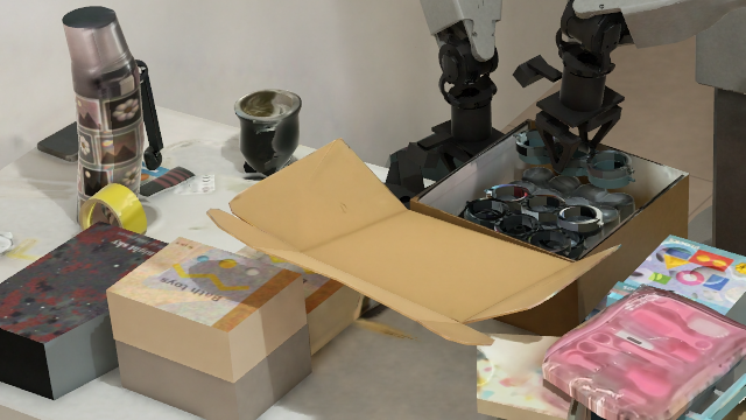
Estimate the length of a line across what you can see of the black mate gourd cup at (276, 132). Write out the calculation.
Physical size: about 8.7 cm
Edge pixels: (240, 132), (299, 132)
Size in the image = 299 - 240 = 59 px
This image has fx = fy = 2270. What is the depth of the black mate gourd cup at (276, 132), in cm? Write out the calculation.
Distance from the camera = focal length * physical size / size in the image = 2270 * 8.7 / 59 = 334.7 cm
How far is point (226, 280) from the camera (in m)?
2.83
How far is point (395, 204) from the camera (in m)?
2.98
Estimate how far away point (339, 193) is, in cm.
293.0
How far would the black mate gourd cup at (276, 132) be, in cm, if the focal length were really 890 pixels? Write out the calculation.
Distance from the camera = focal length * physical size / size in the image = 890 * 8.7 / 59 = 131.2 cm
